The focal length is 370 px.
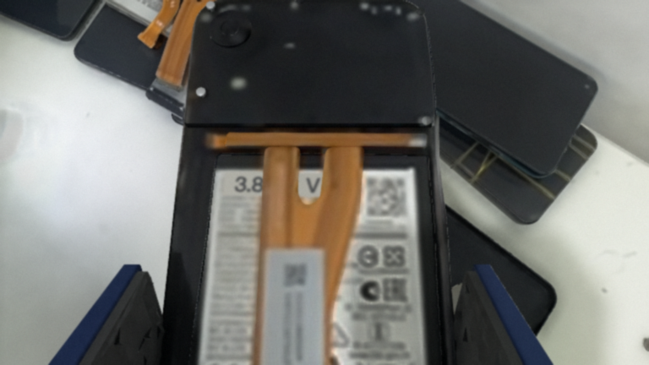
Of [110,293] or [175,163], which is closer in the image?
[110,293]

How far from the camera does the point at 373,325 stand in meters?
0.090

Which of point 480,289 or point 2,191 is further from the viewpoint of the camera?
point 2,191

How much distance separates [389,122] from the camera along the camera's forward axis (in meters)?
0.103

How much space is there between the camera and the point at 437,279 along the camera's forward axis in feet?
0.309

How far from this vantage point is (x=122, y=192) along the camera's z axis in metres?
0.222

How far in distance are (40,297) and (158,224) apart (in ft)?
0.245

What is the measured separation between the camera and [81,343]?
6.6 cm

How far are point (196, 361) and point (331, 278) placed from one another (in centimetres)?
3.8

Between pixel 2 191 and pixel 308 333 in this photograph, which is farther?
pixel 2 191

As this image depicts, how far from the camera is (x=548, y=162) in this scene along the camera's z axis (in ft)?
0.680

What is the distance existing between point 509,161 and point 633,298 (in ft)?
0.336

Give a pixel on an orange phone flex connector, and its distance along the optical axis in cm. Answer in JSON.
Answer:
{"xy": [149, 37], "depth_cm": 23.4}

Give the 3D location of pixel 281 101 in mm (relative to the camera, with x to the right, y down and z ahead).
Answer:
(-12, -23, 105)

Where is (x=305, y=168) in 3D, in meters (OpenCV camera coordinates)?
(-0.005, -0.004, 0.100)

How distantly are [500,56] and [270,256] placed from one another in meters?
0.204

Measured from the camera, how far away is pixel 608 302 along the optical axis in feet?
0.676

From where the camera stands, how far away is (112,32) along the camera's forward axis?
0.791 feet
